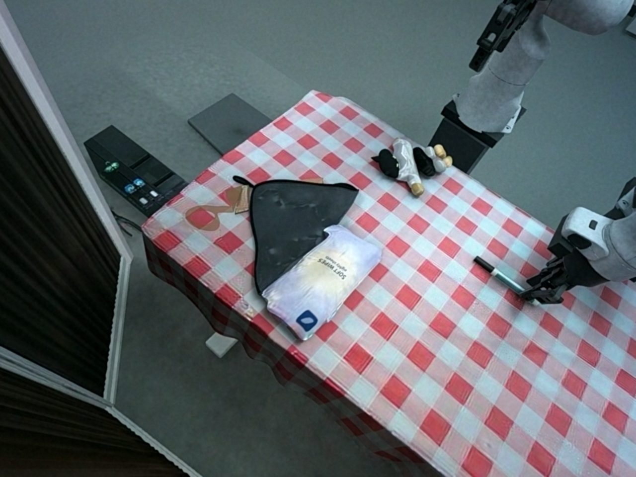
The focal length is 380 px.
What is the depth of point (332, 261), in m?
0.676
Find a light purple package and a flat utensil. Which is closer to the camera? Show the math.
Light purple package: at (316, 278), depth ≈ 65.1 cm
Flat utensil: at (244, 195), depth ≈ 78.6 cm
Compare the depths: 65.1 < 78.6
Closer: light purple package
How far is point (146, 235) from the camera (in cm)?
71.1
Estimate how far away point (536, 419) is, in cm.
65.0
